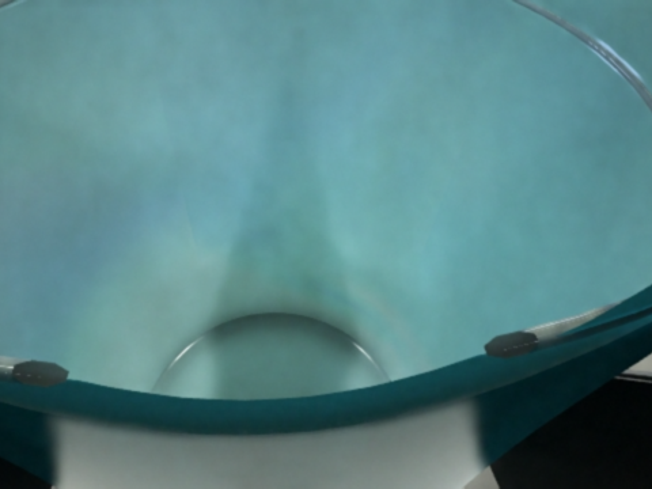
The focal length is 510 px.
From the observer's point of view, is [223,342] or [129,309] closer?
[129,309]

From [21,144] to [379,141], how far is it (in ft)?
0.195

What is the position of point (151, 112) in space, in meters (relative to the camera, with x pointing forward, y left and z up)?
(0.088, 0.031, 0.023)

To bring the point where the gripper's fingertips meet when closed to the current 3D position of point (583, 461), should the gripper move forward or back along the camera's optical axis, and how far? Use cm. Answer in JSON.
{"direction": "back", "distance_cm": 3.2}

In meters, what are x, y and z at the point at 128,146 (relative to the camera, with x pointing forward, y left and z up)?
(0.089, 0.035, 0.018)

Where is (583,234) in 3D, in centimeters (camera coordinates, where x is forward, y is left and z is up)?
(5.9, -2.8, 0.1)

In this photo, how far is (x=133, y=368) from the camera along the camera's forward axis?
109 millimetres

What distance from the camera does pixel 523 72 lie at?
0.070 metres

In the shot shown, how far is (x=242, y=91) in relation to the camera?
9.4 centimetres

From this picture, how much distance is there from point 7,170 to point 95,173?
17 mm

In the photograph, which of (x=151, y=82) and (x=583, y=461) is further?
(x=151, y=82)

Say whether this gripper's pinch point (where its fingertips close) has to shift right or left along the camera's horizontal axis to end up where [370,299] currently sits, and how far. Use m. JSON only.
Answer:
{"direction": "right", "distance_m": 0.019}

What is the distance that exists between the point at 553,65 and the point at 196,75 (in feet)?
0.186

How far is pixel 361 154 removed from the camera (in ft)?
0.323

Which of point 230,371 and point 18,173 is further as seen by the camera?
point 230,371

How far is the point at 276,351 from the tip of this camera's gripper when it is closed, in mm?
33

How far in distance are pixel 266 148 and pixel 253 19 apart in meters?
0.025

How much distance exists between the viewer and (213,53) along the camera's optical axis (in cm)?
8.8

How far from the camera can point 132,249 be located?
0.326 feet

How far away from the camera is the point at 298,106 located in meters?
0.096

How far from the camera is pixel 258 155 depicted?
10.3 cm

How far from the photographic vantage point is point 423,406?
0.80 inches

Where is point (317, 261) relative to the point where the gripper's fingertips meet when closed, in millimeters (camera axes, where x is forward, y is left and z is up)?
(25, -7, 21)

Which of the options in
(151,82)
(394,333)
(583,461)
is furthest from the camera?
(394,333)

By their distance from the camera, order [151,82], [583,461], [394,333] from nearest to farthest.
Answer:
[583,461] → [151,82] → [394,333]

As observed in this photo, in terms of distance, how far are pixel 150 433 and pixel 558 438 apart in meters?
0.066

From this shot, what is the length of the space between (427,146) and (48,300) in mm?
68
